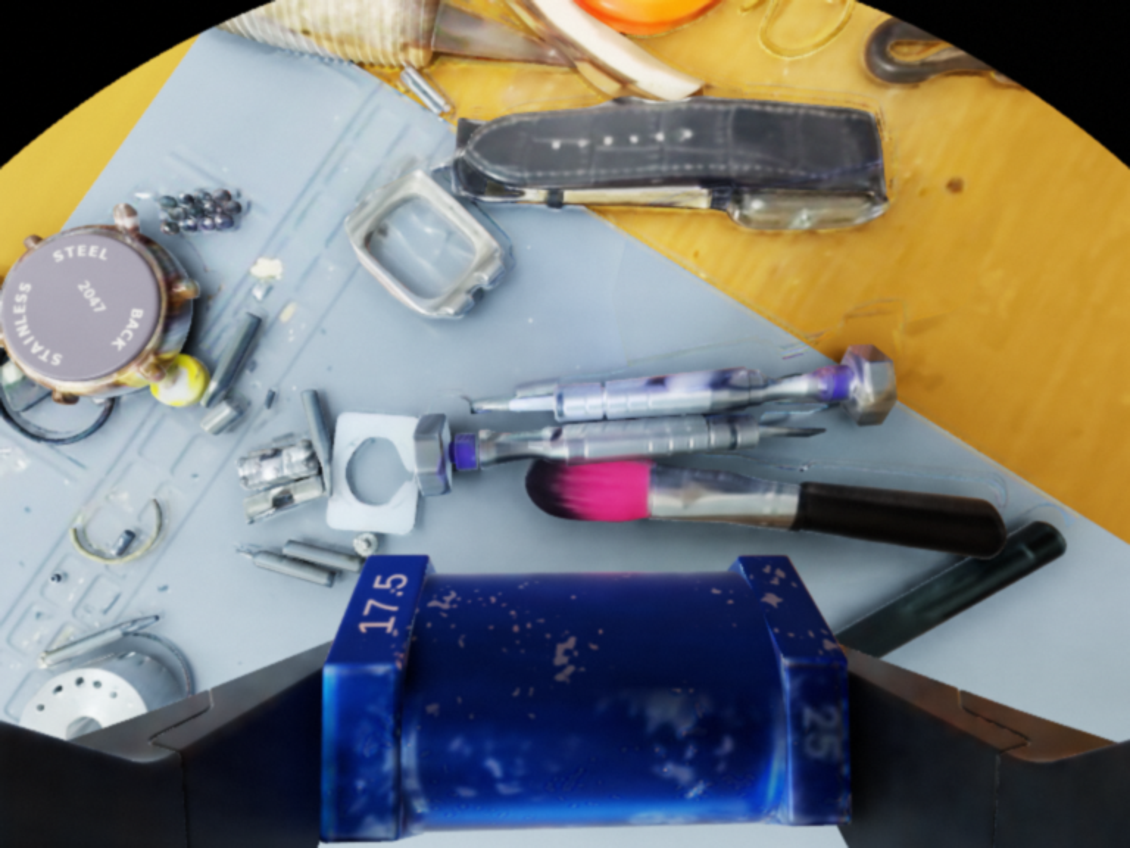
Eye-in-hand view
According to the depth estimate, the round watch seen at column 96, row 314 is 0.147 m from the camera.
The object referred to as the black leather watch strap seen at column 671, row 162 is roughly 0.114 m long.
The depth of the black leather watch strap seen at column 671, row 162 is 0.154 m.
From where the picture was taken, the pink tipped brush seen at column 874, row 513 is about 0.148 m away.
